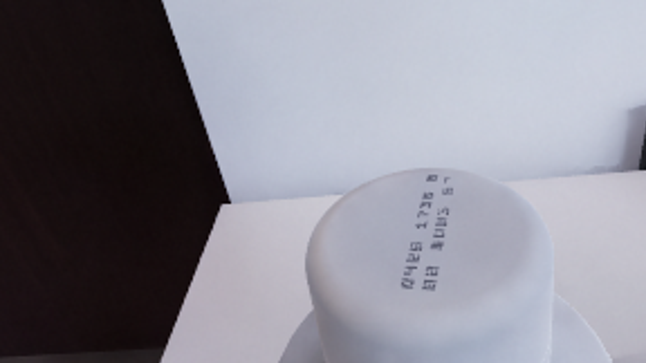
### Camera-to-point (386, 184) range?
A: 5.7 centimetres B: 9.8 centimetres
B

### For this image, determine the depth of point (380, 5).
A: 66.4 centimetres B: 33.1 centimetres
B

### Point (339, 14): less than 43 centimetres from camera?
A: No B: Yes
B

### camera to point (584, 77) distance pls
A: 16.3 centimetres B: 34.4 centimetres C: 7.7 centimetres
B

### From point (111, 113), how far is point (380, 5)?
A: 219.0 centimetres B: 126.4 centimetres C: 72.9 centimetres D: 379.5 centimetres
C

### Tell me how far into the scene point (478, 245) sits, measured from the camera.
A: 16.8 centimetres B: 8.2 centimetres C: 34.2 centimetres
B

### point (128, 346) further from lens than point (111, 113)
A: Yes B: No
A

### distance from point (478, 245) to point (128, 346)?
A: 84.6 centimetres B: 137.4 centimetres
B

